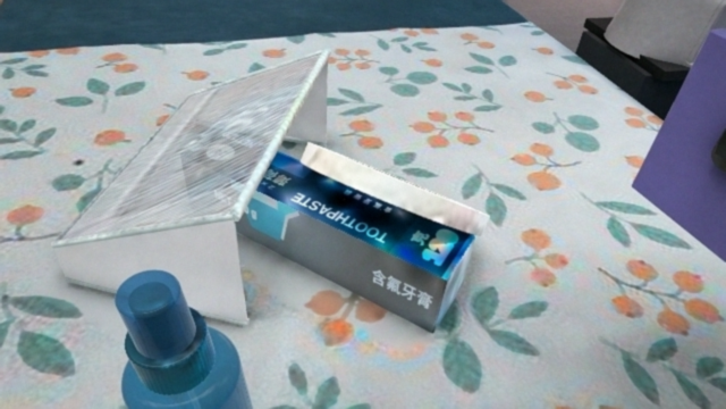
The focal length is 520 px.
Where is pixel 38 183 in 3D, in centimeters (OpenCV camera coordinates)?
(-25.5, -1.6, 40.8)

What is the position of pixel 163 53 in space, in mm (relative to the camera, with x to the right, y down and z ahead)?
(-227, -172, 595)

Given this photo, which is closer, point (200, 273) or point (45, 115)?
point (200, 273)

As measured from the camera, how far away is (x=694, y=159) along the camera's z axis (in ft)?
0.647

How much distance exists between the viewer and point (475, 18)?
2.470 feet

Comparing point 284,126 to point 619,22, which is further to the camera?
point 619,22

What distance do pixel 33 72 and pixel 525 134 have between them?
50.9cm

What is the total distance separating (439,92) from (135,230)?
0.377m

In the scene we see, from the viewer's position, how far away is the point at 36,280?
1.103ft

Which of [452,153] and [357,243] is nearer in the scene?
[357,243]

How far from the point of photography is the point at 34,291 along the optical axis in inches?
12.96

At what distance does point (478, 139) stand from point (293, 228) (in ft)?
0.784

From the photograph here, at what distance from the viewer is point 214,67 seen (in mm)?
578

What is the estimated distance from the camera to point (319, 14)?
0.723 m

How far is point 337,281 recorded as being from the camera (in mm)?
347

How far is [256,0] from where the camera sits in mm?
746

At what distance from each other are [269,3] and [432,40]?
0.242 m
